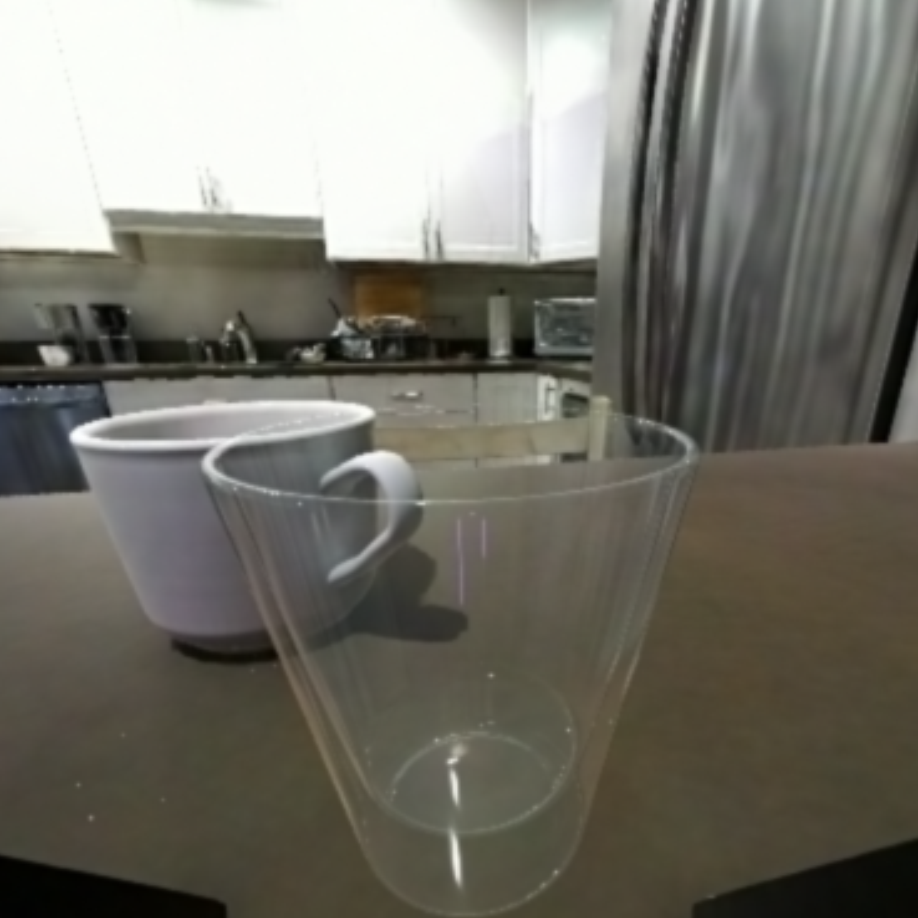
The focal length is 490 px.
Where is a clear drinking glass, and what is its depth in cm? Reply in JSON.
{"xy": [478, 551], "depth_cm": 5.0}
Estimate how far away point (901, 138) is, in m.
0.48
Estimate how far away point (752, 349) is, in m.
0.69
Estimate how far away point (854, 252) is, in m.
0.53
